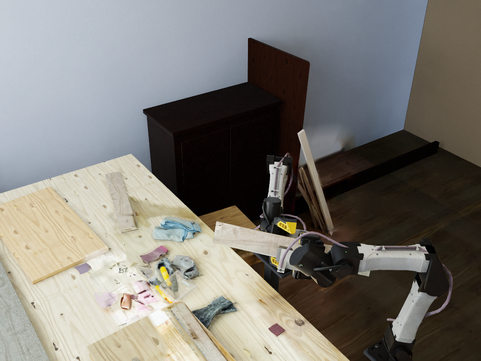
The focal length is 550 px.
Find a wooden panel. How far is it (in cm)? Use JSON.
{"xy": [58, 249], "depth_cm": 209.2}
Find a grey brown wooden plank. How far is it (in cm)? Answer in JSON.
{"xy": [235, 240], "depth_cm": 164.7}
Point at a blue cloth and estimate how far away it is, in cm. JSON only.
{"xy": [175, 231], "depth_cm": 218.2}
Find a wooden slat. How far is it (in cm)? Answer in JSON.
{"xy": [211, 355], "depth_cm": 159.5}
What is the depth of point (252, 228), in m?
2.783
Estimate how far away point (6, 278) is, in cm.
191.7
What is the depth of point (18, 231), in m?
2.184
